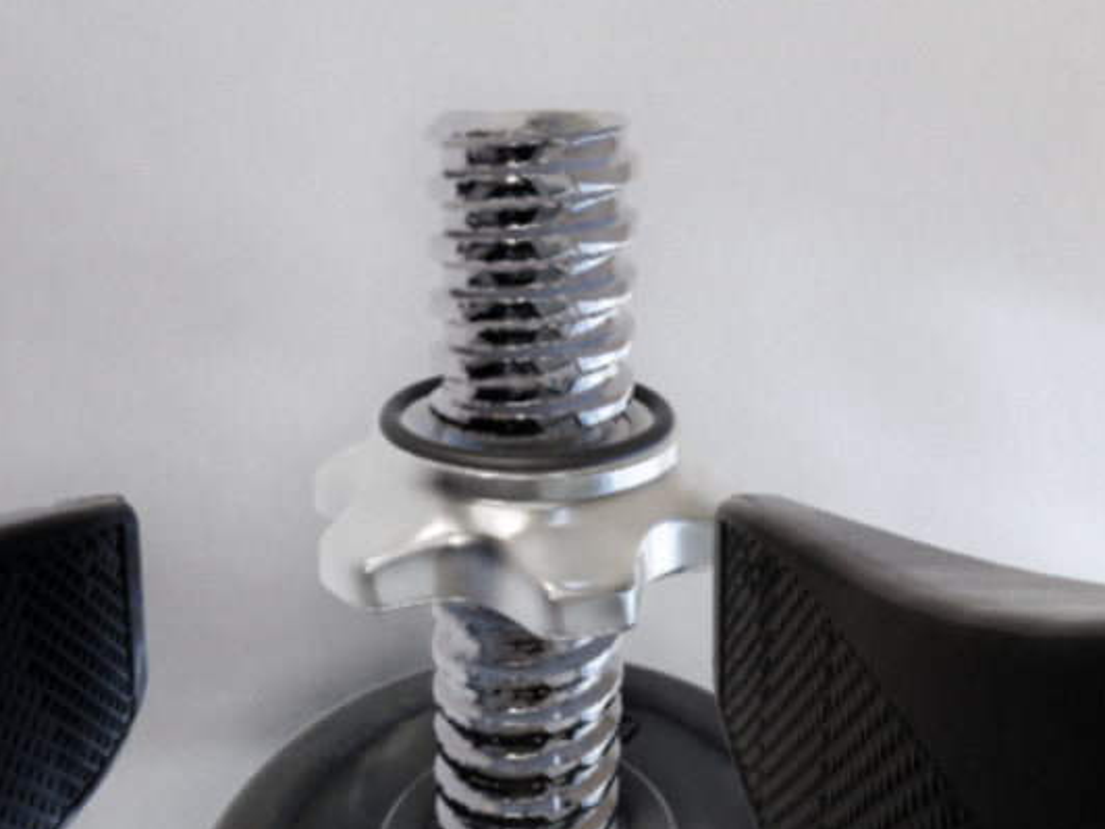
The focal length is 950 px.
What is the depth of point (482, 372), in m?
0.10
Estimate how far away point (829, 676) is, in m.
0.06
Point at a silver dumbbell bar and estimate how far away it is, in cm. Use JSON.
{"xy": [545, 179], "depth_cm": 9.5}
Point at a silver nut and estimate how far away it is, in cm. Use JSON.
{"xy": [393, 491], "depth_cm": 10.3}
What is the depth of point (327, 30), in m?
0.14
